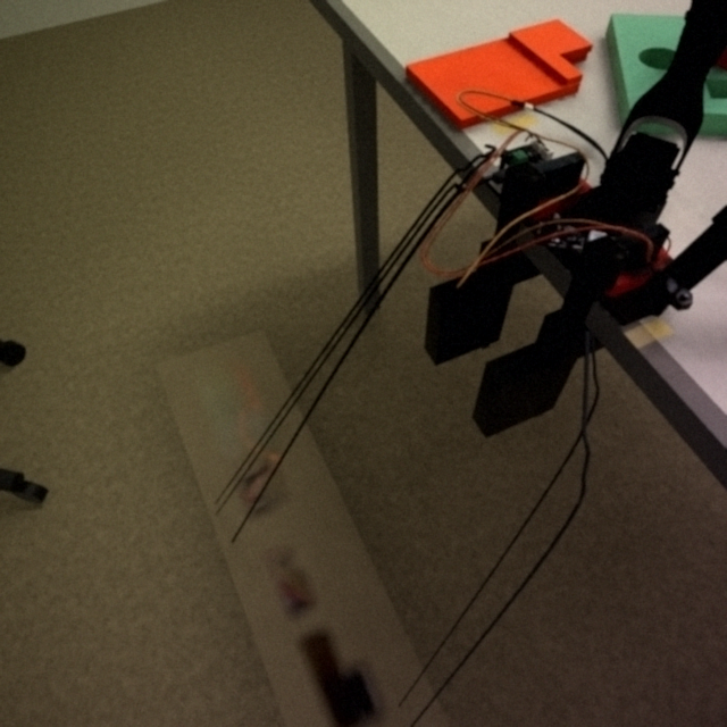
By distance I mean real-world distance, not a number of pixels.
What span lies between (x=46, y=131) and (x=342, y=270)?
45.38 inches

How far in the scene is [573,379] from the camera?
121.7 centimetres

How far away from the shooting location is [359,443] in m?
1.150

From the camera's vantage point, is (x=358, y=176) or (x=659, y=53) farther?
(x=358, y=176)

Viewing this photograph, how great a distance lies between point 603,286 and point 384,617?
774mm

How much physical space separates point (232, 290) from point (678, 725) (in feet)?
3.972

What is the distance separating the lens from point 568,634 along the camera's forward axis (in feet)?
3.084

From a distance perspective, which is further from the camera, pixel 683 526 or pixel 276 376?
pixel 276 376

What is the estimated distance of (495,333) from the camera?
554 millimetres

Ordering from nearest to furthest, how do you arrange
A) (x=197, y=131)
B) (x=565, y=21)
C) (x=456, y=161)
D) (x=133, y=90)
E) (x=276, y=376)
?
(x=456, y=161) < (x=565, y=21) < (x=276, y=376) < (x=197, y=131) < (x=133, y=90)

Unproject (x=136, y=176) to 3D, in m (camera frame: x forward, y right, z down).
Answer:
(1.661, -0.664, -0.547)

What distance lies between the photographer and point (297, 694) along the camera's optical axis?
2.968ft

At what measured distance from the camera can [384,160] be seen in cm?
166.1

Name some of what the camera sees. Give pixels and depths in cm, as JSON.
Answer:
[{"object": "orange stepped block", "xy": [520, 56], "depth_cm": 56.3}, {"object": "black cable", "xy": [420, 241], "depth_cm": 46.5}]

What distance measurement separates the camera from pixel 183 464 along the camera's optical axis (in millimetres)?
1139

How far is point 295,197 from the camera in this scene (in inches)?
62.38

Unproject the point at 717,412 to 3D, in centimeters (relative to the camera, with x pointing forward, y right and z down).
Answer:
(34.8, 21.7, 3.0)

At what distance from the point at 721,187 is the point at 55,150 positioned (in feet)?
6.103
